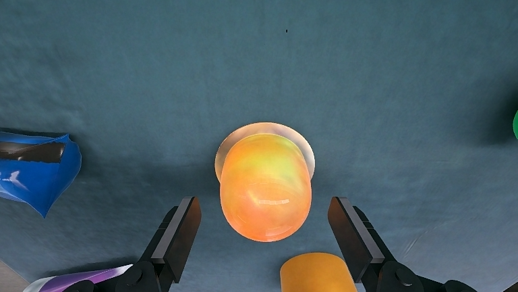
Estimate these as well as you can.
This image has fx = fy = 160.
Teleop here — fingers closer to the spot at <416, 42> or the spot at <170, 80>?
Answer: The spot at <170, 80> is closer.
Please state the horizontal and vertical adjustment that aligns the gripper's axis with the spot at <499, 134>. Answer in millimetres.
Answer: The in-plane displacement from the gripper axis to the spot at <499, 134> amounts to 183 millimetres right and 33 millimetres up.
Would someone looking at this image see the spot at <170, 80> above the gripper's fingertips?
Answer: Yes.
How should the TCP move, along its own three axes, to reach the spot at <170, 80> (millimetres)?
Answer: Move 64 millimetres left, 72 millimetres up and 37 millimetres forward.
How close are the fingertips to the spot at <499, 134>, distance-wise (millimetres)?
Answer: The gap is 189 millimetres.
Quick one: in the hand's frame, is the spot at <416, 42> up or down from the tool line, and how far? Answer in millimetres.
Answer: In the end effector's frame, the vertical correction needed to align with the spot at <416, 42> is 93 millimetres up.
